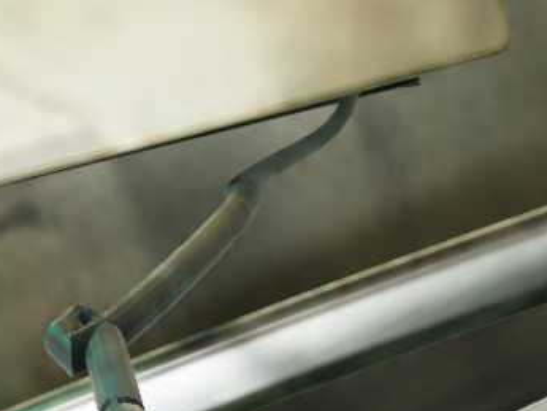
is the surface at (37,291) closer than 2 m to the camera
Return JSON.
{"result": true}

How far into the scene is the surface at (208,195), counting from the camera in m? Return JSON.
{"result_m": 1.186}

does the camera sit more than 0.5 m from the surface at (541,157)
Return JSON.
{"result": true}

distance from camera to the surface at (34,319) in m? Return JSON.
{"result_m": 1.197}

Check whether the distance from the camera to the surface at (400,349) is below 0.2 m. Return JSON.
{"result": false}

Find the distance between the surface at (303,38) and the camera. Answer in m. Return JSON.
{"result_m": 0.462}

